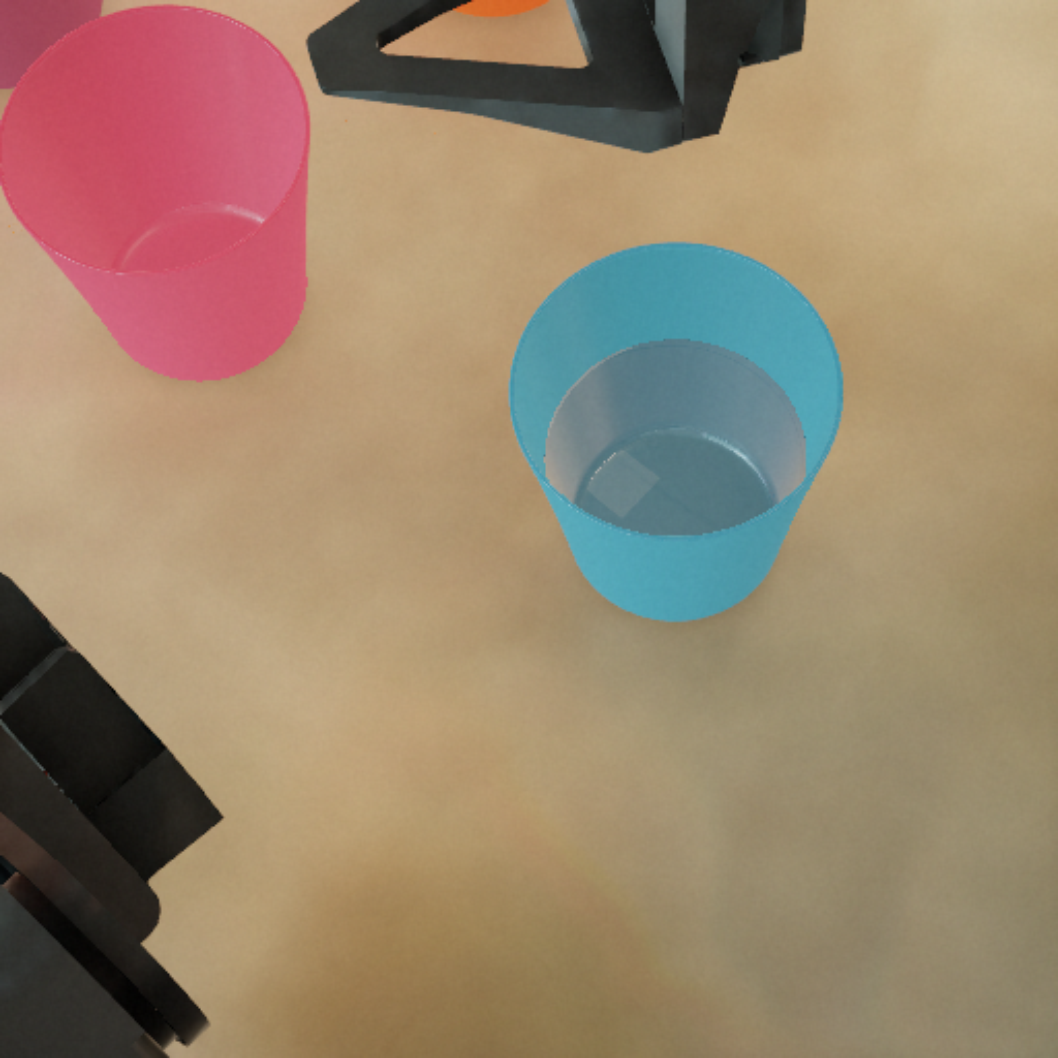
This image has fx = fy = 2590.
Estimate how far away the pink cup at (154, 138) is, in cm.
68.8
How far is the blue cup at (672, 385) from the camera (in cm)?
66.2
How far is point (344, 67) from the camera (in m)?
0.57
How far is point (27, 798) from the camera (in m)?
0.47
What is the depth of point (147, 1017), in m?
0.38
